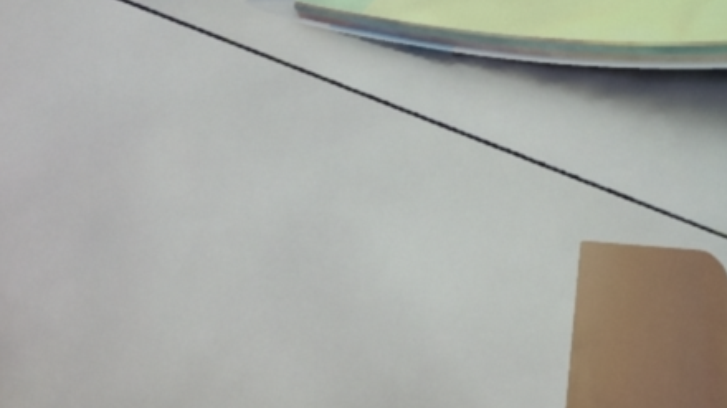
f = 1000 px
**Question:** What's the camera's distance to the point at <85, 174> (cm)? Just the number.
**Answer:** 48.7

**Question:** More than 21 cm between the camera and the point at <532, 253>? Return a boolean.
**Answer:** True

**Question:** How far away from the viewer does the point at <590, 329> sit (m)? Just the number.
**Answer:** 0.163

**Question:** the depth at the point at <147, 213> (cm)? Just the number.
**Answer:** 45.8

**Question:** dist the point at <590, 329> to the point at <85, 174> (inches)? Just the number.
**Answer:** 14.5

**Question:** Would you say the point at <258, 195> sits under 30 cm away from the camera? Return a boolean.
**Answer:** False

